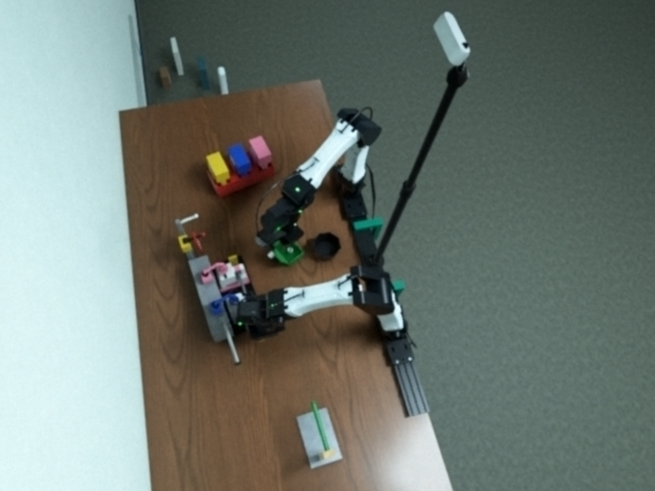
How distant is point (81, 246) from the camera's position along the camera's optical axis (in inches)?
41.94

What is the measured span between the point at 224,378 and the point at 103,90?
41.74 inches

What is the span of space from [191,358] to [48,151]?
28.35 inches

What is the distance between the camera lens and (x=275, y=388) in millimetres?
1397

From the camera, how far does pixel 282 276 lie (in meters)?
1.545

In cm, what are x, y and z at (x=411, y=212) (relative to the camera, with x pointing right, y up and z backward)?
(43.3, 17.7, -254.9)

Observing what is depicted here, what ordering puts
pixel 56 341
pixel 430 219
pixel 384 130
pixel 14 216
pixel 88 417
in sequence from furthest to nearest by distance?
pixel 384 130, pixel 430 219, pixel 88 417, pixel 56 341, pixel 14 216

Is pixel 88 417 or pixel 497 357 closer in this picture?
pixel 88 417

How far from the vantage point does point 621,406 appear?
2223mm

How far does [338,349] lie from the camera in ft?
4.799

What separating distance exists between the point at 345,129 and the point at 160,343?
0.837 metres

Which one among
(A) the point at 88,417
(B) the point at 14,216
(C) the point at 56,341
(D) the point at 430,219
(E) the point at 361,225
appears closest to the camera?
(B) the point at 14,216

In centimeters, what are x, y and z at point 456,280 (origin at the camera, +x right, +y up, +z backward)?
(62.9, -17.1, -240.7)

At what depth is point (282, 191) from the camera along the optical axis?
1.288 metres

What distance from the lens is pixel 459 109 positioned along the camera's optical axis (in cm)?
287.0

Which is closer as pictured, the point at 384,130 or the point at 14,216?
the point at 14,216

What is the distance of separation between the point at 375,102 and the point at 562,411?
1867mm

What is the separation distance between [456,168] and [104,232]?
1978 millimetres

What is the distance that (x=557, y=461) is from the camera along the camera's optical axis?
2.099 meters

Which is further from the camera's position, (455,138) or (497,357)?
(455,138)

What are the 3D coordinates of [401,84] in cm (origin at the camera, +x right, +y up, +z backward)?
(44.0, 97.3, -291.7)

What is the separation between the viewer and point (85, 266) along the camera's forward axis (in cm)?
106.6

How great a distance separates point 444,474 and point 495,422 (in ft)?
2.963
